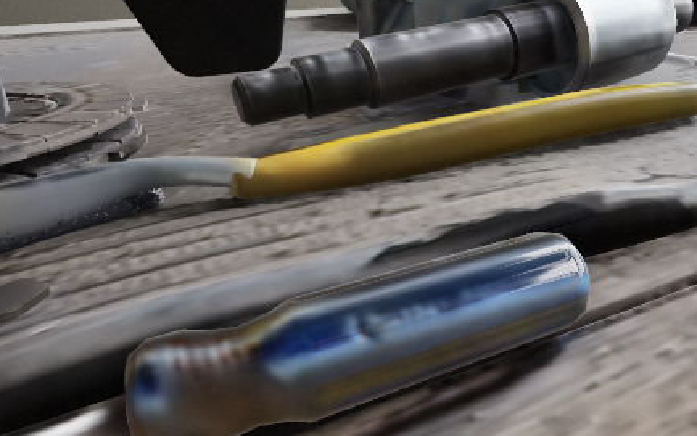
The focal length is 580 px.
true distance the spot at pixel (216, 41) to the screwdriver located at (449, 327): 4.3cm
the screwdriver located at (449, 327) depth value: 7.4cm
distance from the spot at pixel (626, 76) to the spot at pixel (546, 205): 10.2cm
